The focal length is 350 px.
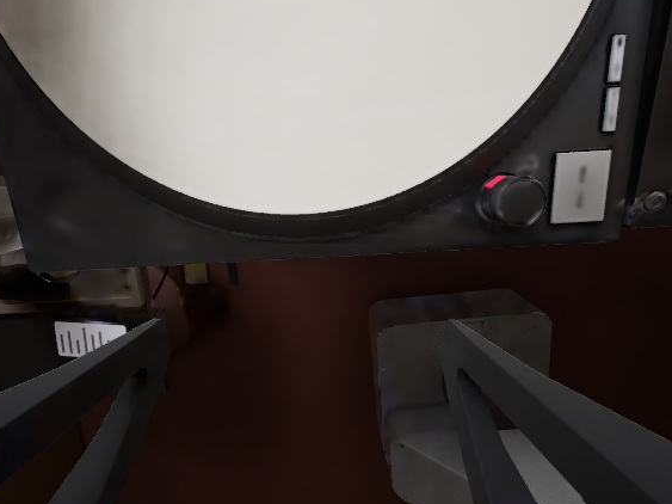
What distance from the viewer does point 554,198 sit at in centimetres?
19.5

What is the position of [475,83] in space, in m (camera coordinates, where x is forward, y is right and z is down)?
(0.169, 0.067, -0.082)

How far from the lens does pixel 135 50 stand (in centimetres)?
16.3

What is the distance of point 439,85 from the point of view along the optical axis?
169 millimetres

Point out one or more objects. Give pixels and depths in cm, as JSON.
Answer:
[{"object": "dark turntable", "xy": [523, 197], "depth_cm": 17.5}]

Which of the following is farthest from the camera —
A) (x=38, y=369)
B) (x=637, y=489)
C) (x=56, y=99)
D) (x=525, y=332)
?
(x=525, y=332)

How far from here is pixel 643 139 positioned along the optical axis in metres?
0.18

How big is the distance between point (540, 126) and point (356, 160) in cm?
10.2

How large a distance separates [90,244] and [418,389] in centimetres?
100.8

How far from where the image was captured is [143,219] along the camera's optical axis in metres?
0.20

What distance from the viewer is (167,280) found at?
3.718ft

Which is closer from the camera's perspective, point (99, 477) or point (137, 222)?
point (99, 477)

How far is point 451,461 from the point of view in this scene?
887 mm

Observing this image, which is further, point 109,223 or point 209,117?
point 109,223

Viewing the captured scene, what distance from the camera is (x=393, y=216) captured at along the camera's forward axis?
0.635 ft

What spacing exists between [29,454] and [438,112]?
0.608 feet

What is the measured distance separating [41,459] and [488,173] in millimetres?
1592

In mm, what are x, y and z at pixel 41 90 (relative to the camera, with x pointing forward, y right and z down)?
(170, -148, -81)
